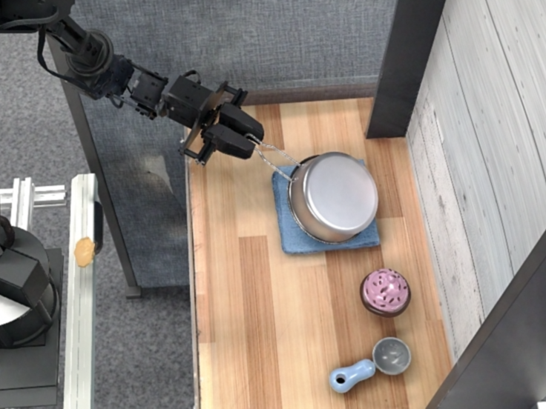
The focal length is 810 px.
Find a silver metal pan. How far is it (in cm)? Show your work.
Pixel: (342, 210)
Endpoints: (287, 194), (350, 155)
Apparent span = √((350 - 287)² + (194 - 155)²) = 74 px
Actual span ≈ 7.9 cm
Depth = focal length · actual span / apparent span = 810 · 7.9 / 74 = 86.5 cm
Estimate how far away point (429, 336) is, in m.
0.814
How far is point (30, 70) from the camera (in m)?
1.772
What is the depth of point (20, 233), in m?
0.784
